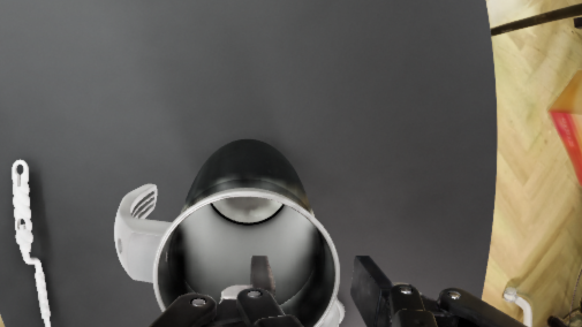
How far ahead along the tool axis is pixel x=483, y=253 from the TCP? 20.7 cm.
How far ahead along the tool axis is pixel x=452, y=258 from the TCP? 20.9 cm.
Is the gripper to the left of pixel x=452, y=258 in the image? Yes.
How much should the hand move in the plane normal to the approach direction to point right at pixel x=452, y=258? Right: 23.1 cm, then down: 8.7 cm.
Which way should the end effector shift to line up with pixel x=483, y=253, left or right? Right.
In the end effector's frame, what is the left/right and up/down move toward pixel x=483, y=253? Right: 28.2 cm, then down: 8.3 cm.
